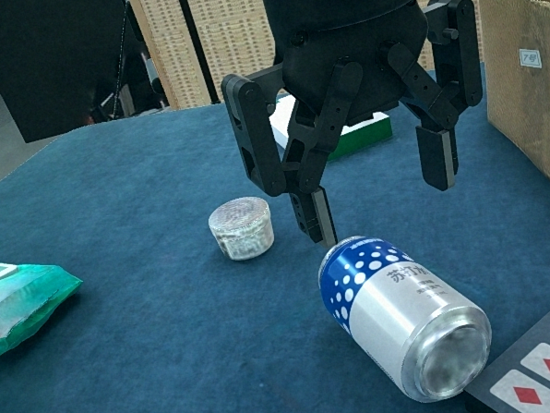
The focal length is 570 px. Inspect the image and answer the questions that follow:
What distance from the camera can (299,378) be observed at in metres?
0.382

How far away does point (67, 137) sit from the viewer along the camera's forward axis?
0.996 metres

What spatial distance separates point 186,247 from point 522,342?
334 mm

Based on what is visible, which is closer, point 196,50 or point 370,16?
point 370,16

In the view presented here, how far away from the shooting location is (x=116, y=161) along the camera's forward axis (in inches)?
32.71

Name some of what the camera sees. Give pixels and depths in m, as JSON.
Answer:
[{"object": "round lidded container", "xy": [262, 242], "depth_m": 0.515}, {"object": "blue white can", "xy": [377, 300], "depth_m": 0.335}]

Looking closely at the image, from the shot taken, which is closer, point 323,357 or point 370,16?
point 370,16

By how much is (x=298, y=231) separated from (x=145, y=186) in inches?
10.57

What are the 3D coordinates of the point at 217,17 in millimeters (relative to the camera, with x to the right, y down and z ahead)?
(-152, -499, 1514)

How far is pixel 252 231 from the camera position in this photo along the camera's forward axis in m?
0.503

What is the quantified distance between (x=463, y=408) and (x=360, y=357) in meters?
0.077

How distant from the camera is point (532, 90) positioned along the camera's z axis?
1.615 feet

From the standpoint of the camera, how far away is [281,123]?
2.361 ft

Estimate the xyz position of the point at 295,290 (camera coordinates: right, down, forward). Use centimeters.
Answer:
(1.7, 6.8, 46.4)

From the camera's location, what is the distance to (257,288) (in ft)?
1.575

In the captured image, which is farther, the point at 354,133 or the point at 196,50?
the point at 196,50

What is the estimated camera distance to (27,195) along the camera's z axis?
0.808 m

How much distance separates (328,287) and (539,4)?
276 millimetres
